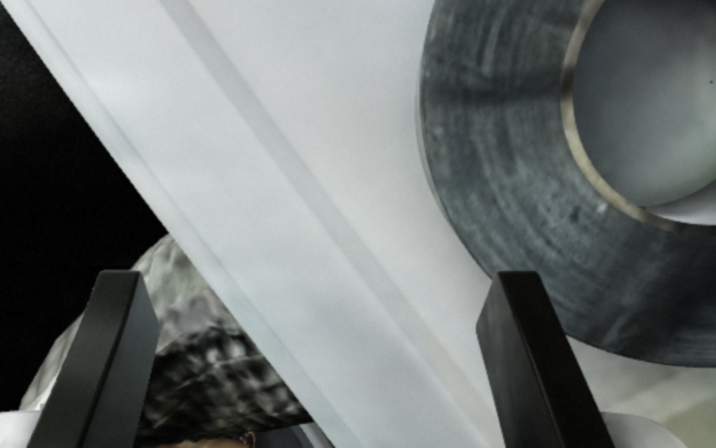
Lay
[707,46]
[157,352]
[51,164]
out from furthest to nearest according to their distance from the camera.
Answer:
[51,164]
[157,352]
[707,46]

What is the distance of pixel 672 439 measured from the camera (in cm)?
7.2

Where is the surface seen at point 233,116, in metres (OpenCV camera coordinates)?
(-0.047, -0.041, 0.190)

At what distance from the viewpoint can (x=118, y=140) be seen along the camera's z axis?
0.642ft

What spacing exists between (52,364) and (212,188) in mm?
136

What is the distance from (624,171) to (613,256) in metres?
0.06

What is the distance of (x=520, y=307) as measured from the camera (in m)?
0.09

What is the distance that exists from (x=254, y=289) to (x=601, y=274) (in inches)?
4.75

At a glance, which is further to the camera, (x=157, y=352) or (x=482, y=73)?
(x=157, y=352)

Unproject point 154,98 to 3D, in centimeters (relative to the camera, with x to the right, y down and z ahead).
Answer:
(-7.8, -4.8, 19.1)

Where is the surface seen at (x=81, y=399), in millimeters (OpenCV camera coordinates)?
(-39, 24, 67)

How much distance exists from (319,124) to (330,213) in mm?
35

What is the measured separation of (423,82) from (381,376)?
0.374ft

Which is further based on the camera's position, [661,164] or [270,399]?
[270,399]

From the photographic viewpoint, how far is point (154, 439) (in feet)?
0.80

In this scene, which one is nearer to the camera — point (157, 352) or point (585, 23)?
point (585, 23)

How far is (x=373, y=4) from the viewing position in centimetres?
18.9

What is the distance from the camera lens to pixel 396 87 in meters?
0.19

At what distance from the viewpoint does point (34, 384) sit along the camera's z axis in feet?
0.78

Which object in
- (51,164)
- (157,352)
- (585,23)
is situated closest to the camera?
(585,23)

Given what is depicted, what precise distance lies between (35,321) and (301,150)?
1.254 feet

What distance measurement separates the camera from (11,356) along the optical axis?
419 mm

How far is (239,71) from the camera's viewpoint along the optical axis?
0.634 ft
